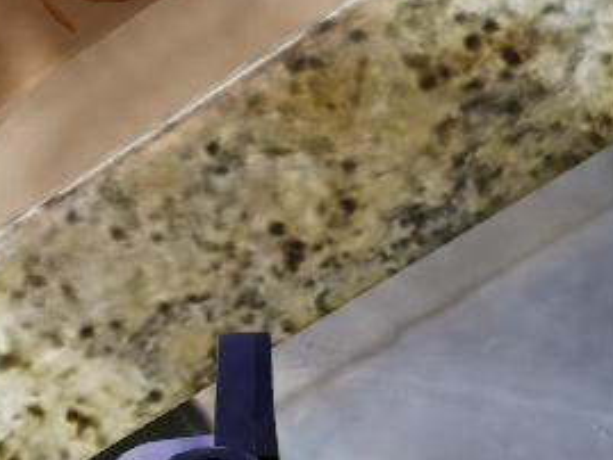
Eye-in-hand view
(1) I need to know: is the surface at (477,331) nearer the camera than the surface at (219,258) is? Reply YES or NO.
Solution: NO
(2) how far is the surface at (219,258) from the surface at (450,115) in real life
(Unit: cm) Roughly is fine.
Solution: 10cm
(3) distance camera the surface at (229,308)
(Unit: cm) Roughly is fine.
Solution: 45cm
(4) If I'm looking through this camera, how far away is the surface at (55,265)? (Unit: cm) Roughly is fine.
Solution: 44cm
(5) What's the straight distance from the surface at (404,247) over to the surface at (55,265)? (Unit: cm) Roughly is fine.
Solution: 13cm
